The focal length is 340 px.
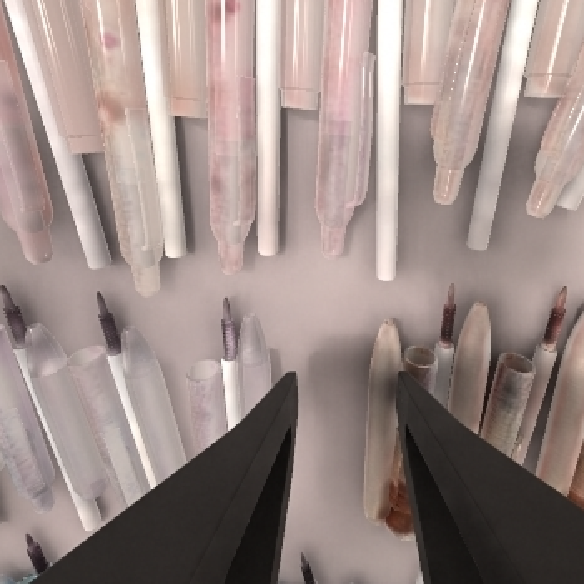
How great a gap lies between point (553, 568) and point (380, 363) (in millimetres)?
70

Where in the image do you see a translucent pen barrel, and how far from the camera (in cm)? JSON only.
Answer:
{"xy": [47, 5], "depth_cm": 7.6}

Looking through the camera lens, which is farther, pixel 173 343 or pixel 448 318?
pixel 173 343

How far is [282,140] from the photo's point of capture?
0.091 m

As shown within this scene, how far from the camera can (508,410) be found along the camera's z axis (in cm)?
11.0

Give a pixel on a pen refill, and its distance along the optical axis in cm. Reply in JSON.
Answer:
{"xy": [516, 65], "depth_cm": 6.7}

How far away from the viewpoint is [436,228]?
96mm

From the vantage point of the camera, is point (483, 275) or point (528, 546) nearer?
point (528, 546)

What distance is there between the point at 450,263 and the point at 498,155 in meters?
0.035

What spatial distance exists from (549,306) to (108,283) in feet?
0.473

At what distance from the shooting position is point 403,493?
0.439 ft

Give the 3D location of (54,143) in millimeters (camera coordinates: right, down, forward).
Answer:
(-61, -42, 96)

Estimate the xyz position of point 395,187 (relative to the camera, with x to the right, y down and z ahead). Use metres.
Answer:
(0.030, -0.031, 0.087)

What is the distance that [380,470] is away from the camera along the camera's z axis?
0.129m

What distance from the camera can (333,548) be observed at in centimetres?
17.2

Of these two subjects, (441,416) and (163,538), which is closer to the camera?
(163,538)

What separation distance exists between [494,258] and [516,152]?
0.033 m

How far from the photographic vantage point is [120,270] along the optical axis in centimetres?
11.9

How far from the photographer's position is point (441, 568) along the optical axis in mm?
81
